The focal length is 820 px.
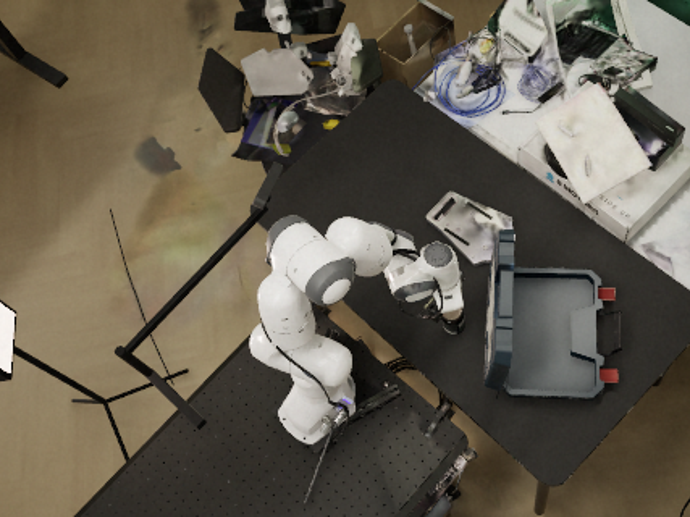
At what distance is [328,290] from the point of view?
163.8cm

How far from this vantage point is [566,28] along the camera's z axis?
2.714m

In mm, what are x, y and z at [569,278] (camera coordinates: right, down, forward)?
(654, 59, 2388)

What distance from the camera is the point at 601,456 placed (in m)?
2.875

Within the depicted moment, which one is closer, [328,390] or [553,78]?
[328,390]

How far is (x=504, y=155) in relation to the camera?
8.667 feet

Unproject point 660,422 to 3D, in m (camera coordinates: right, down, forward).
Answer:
(1.112, 0.579, 2.886)

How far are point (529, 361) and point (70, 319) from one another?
81.49 inches

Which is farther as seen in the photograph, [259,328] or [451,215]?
[451,215]

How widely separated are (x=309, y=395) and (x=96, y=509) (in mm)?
715

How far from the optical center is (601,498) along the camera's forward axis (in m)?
2.817

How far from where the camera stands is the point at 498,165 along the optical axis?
260.1 centimetres

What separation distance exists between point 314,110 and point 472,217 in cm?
88.4

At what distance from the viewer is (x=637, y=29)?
2.751 m

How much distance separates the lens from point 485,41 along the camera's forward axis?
2798 millimetres

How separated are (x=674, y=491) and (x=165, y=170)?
2.470 metres

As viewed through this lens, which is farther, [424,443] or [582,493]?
[582,493]
